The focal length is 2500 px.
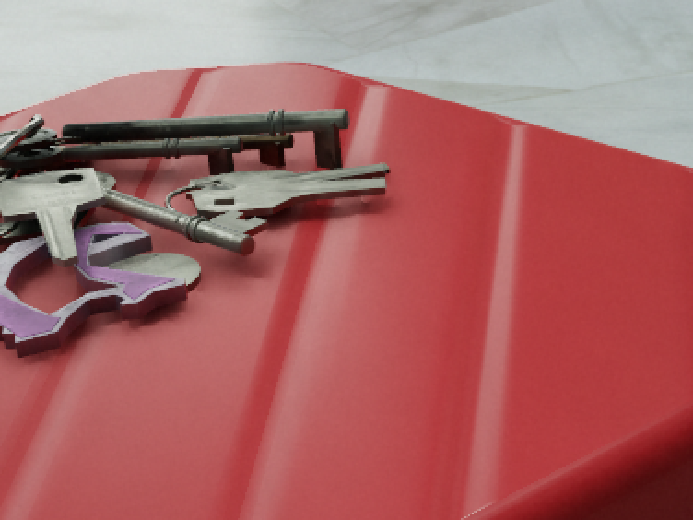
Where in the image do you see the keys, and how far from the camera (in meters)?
(131, 133), 0.645 meters

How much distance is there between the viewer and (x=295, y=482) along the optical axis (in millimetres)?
487

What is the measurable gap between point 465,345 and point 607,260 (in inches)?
2.09

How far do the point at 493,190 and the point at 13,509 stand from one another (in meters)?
0.184

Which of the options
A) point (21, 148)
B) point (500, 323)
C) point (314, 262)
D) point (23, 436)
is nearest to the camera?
point (23, 436)

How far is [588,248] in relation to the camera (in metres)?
0.585

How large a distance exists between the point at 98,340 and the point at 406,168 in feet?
0.385

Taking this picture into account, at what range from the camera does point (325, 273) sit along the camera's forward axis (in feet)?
1.914

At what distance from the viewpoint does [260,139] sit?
649 millimetres

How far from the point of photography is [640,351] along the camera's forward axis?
1.741ft

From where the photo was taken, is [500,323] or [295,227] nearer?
[500,323]

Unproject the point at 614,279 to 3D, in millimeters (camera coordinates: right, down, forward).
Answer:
(61, 4, 567)

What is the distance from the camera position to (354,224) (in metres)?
0.610

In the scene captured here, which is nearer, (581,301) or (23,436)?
(23,436)

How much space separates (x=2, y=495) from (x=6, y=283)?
0.097 metres

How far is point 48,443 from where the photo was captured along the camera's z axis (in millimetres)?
512

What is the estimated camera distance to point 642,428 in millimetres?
498

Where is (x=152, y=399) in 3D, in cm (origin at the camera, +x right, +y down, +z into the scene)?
(-4.1, 2.9, 52.7)
